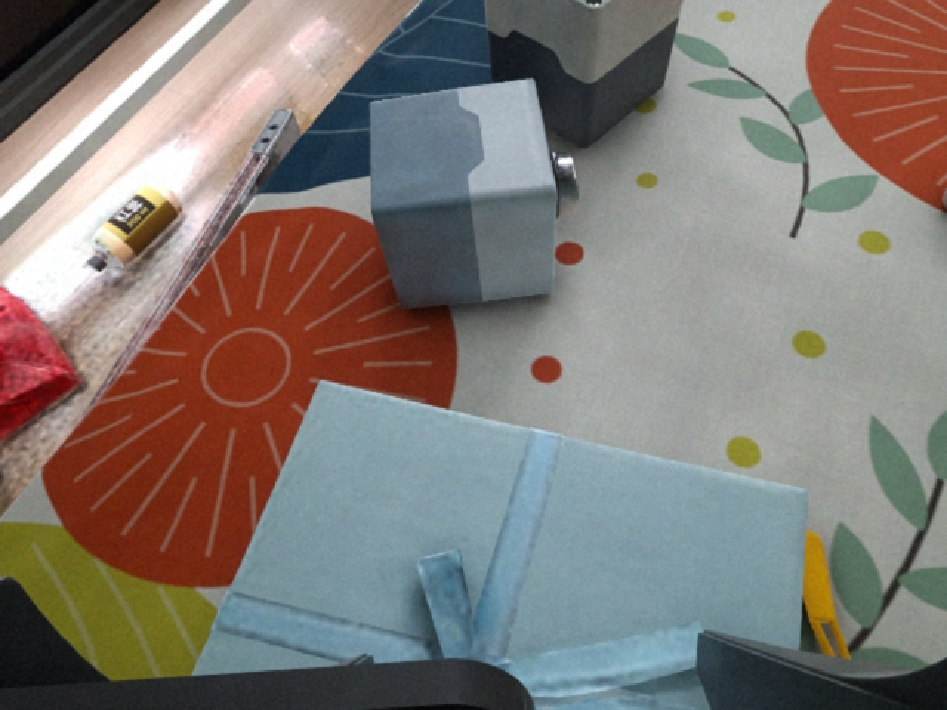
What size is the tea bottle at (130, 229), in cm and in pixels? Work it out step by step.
Physical span ≈ 21.9 cm
Endpoints: (91, 268), (171, 189)
Span in pixels = √((171 - 91)² + (268 - 189)²) = 112 px
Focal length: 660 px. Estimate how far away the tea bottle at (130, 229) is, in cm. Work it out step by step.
Depth = focal length × physical span / span in pixels = 660 × 21.9 / 112 = 129.1 cm
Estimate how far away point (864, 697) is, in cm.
8.0
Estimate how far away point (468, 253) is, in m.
0.279
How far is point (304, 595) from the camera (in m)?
0.181
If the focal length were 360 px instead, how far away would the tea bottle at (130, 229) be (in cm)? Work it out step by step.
Depth = focal length × physical span / span in pixels = 360 × 21.9 / 112 = 70.4 cm
